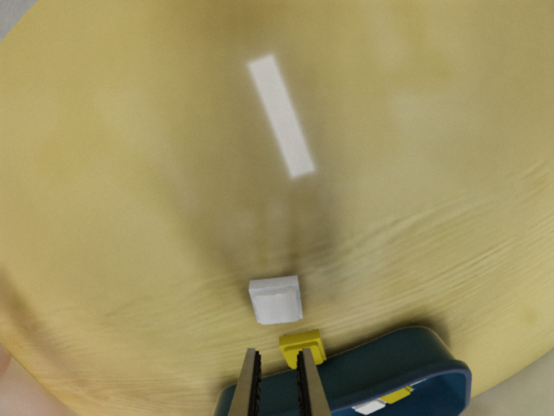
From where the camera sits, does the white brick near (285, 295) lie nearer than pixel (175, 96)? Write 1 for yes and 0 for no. 0
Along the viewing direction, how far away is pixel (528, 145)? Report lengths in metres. Pixel (528, 145) sits about 0.14 metres away.
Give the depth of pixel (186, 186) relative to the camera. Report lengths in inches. 6 inches, roughly.
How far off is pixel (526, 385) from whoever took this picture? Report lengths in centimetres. About 25 centimetres.
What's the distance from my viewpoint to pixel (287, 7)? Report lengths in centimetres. It's roughly 11 centimetres from the lens.
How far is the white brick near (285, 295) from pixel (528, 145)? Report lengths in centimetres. Just about 20 centimetres.
